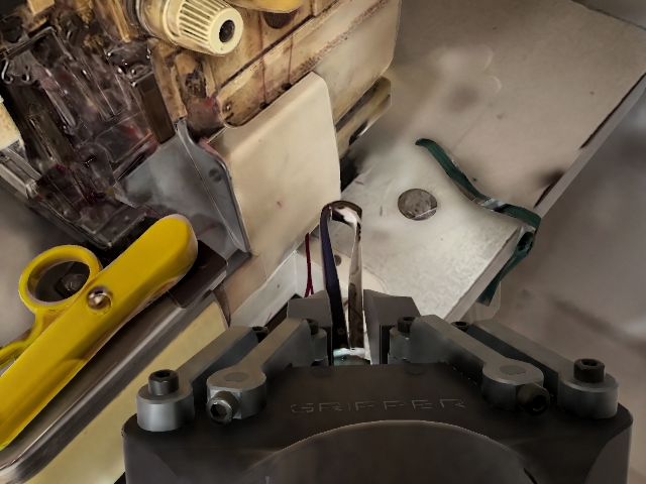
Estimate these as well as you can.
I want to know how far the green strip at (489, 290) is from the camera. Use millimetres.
430 millimetres
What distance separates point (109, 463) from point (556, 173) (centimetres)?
28.4 centimetres
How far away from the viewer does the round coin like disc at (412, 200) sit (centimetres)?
36.6 centimetres
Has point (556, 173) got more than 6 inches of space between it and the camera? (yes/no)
Yes
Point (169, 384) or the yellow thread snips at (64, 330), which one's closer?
Point (169, 384)
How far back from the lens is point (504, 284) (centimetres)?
84.1 centimetres
